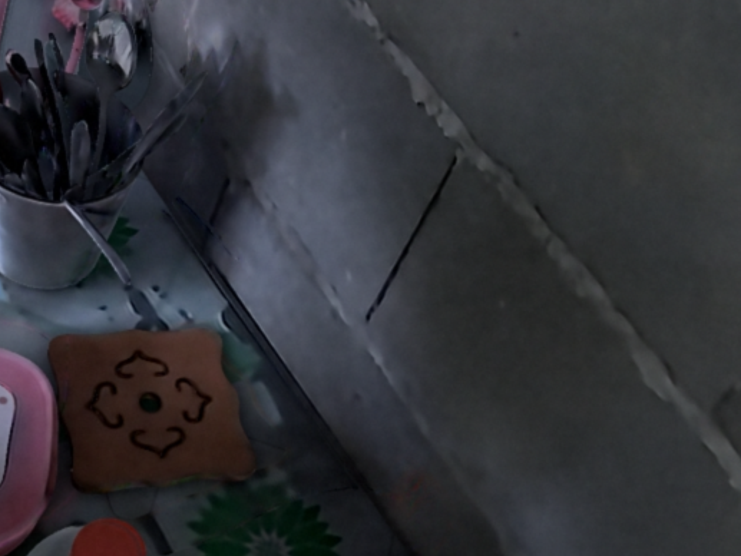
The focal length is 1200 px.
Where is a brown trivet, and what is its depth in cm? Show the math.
Pixel: (136, 377)
Endpoints: (58, 416), (237, 399)
Apparent size = sqrt((237 - 58)^2 + (416 - 399)^2) = 180 px
Actual size ≈ 14.5 cm
Depth = focal length * actual size / apparent size = 1200 * 14.5 / 180 = 96.7 cm
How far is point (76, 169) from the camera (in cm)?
84.6
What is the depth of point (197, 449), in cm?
93.4
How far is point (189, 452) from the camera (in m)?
0.931
